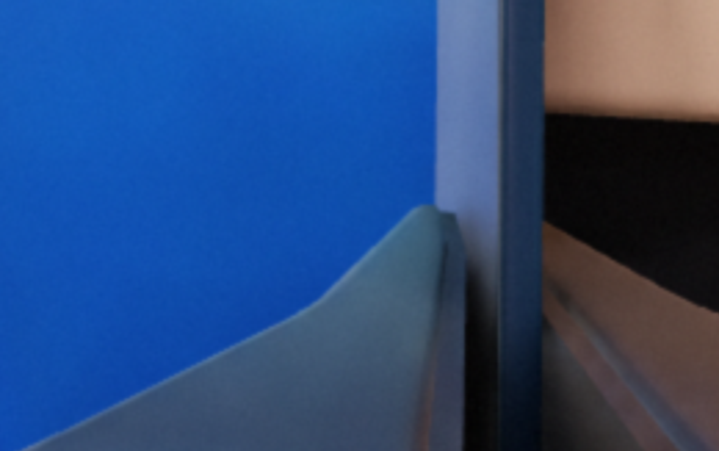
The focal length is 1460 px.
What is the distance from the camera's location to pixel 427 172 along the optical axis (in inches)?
8.56

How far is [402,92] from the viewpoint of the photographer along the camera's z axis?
0.216m

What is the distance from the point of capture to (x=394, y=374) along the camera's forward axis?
49mm

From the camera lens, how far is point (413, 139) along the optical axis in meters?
0.217

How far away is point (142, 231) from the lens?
22.4cm

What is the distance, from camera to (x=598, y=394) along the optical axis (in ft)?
0.161

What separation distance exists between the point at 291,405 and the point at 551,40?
0.031 metres

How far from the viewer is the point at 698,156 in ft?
0.427

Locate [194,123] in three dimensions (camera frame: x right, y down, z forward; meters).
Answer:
(-0.025, -0.015, 0.220)

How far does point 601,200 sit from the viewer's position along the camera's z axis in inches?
5.16

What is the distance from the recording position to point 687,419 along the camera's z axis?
43mm

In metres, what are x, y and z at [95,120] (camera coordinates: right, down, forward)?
(-0.040, -0.016, 0.222)

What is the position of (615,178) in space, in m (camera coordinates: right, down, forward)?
(0.023, -0.004, 0.131)
